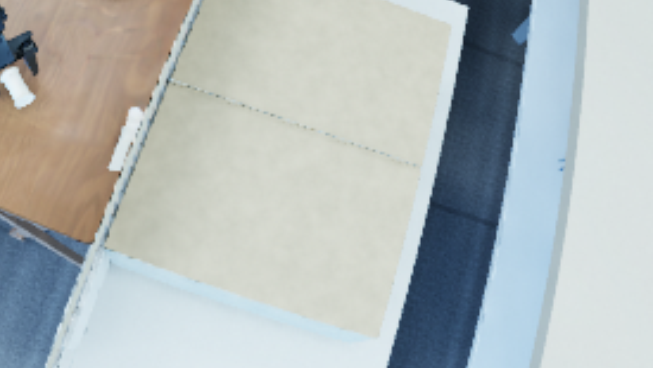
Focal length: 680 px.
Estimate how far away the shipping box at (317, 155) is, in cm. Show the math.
Actual size ≈ 37.5 cm
Edge pixels: (161, 101), (415, 189)
Apparent size = sqrt((415 - 161)^2 + (189 - 101)^2) = 269 px
Depth = focal length * actual size / apparent size = 680 * 37.5 / 269 = 94.8 cm
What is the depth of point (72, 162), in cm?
90.9
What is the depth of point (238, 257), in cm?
86.2
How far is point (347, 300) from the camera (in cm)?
85.6
